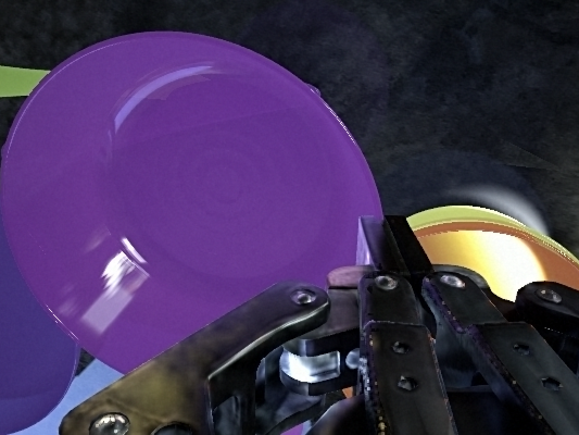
* **the spot at pixel (141, 397) distance to camera:** 0.093 metres
* **distance from the spot at pixel (141, 397) to the spot at pixel (511, 419):** 0.058 metres
* **larger camera distance the spot at pixel (450, 282) or the spot at pixel (181, 404):** the spot at pixel (450, 282)
* **depth of the spot at pixel (342, 407):** 0.096 metres
